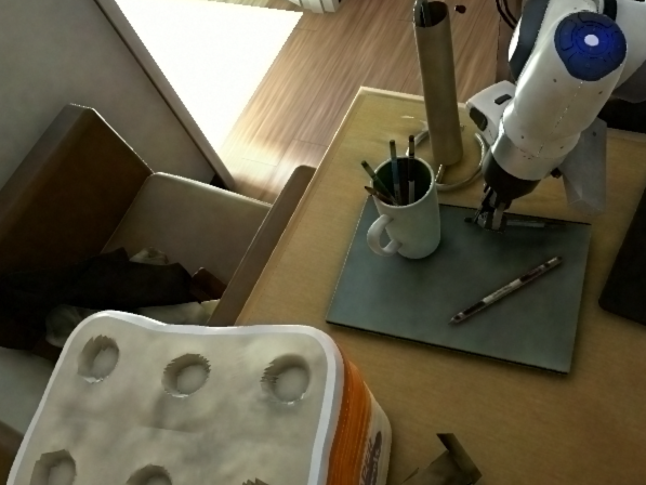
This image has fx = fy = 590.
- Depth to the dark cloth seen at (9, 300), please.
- around 50.5 in
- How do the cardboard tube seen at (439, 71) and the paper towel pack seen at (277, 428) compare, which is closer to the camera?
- the paper towel pack
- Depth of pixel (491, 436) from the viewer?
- around 29.2 in
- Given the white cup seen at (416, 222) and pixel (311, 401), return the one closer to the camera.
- pixel (311, 401)
